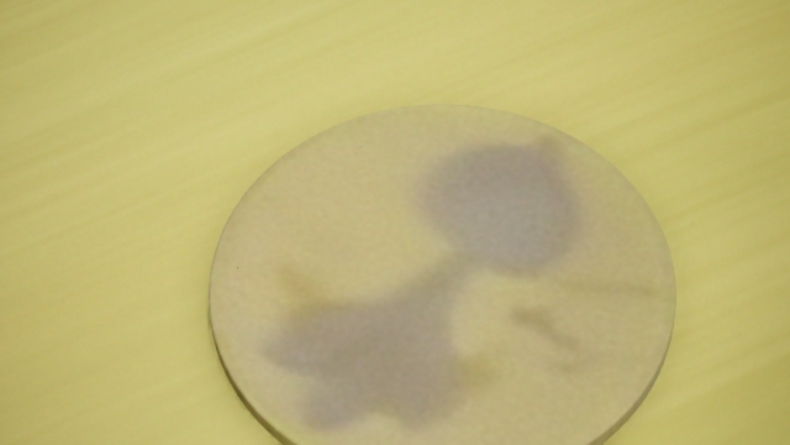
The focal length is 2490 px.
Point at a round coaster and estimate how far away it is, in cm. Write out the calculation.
Position in the image: (538, 261)
Edge pixels: (209, 274), (675, 274)
Size in pixels = 675 - 209 = 466 px
True size ~ 8.9 cm
Distance from the camera = focal length * true size / size in pixels = 2490 * 8.9 / 466 = 47.6 cm
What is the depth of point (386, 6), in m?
0.52
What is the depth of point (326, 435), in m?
0.45
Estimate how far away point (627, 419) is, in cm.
45.9
